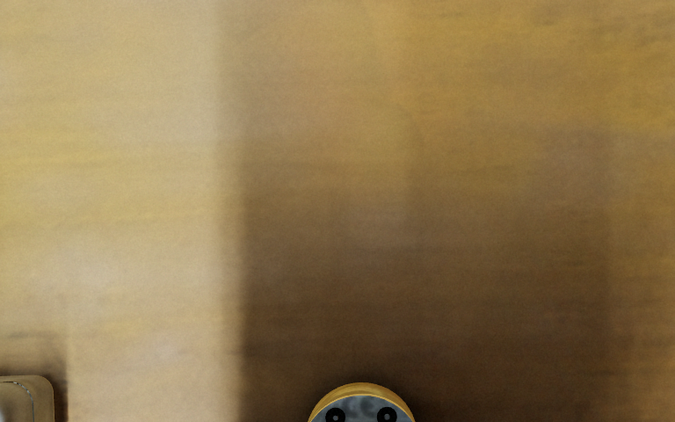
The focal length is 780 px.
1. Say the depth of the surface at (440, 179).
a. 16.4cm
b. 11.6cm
a
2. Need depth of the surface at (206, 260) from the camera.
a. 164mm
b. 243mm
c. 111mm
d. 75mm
a
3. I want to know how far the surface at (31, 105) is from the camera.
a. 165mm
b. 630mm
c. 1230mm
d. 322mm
a
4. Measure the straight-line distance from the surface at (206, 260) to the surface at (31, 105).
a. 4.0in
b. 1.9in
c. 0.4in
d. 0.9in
b
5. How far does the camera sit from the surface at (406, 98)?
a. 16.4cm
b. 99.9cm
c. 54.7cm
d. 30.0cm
a
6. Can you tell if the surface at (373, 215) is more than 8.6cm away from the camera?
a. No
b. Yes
b
